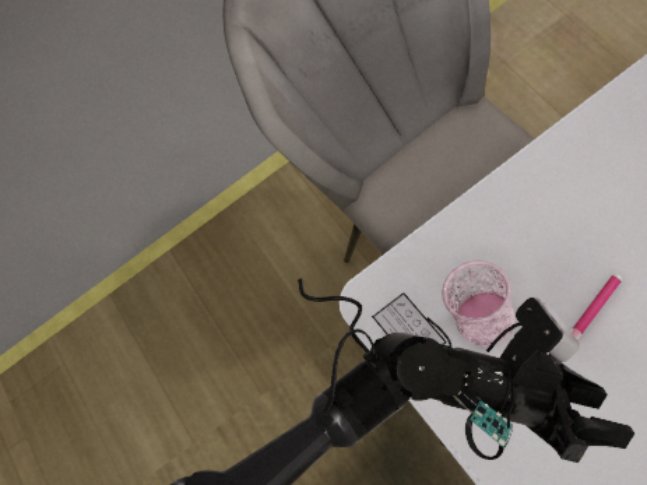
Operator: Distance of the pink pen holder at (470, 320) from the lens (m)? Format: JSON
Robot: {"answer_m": 1.22}
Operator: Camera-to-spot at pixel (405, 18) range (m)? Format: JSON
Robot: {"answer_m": 1.70}
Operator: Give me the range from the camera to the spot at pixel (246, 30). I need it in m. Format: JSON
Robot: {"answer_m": 1.56}
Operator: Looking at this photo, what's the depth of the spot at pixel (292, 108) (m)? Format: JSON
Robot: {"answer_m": 1.64}
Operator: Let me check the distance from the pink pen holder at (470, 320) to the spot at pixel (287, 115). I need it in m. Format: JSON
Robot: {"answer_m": 0.56}
